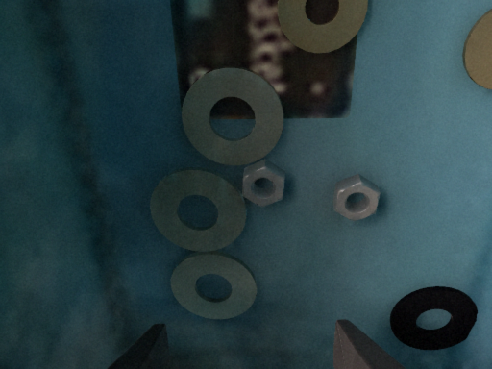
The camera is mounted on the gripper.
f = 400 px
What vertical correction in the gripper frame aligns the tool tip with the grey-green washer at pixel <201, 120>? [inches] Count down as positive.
-2.1
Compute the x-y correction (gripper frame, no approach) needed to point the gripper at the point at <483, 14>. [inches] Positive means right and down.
(1.8, -3.0)
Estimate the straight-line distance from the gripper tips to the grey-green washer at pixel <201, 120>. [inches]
2.2
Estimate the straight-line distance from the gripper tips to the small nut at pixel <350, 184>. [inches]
1.8
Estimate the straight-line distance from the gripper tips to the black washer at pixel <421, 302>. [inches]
2.0
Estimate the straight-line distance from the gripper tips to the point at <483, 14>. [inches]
3.5
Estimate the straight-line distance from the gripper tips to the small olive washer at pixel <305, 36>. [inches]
2.9
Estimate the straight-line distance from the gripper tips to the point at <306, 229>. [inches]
1.3
